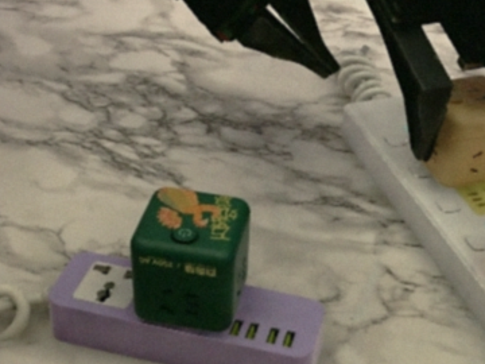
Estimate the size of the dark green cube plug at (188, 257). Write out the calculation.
True size ≈ 7.7 cm
Edge pixels: (178, 326), (199, 191)
Size in pixels = √((199 - 178)² + (326 - 191)²) = 137 px
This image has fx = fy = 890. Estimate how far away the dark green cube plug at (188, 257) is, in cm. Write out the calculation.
Distance from the camera = focal length × true size / size in pixels = 890 × 7.7 / 137 = 50.0 cm
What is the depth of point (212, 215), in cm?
49.6
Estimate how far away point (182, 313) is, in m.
0.497
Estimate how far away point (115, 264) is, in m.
0.544
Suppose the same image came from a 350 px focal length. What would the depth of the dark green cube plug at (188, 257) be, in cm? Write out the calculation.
Distance from the camera = focal length × true size / size in pixels = 350 × 7.7 / 137 = 19.7 cm
